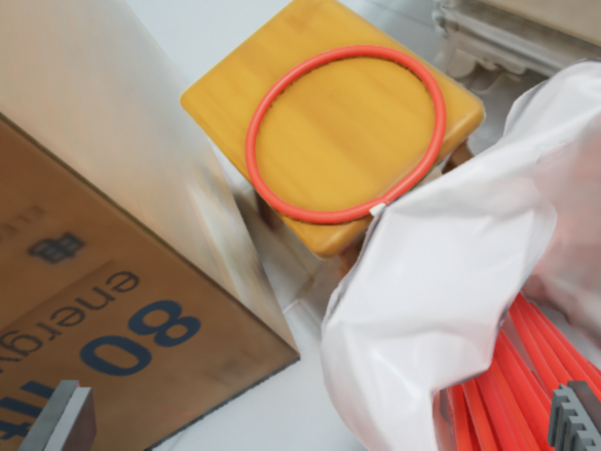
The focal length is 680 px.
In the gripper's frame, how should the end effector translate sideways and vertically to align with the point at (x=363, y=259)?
Shift 2.7 centimeters to the right and 6.5 centimeters down.

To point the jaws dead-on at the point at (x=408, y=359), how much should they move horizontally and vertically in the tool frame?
The sideways and vertical offset from the gripper's axis to the point at (x=408, y=359) is 4.8 centimeters to the right and 10.7 centimeters down.

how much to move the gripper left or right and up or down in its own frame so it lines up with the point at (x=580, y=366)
The in-plane displacement from the gripper axis to the point at (x=580, y=366) amounts to 18.9 centimeters to the right and 18.9 centimeters down.

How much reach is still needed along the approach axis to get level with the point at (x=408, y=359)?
Looks like 17.9 centimeters.

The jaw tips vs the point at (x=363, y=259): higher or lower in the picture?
The jaw tips are lower in the picture.

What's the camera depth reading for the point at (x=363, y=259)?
Maybe 35.4 centimeters.

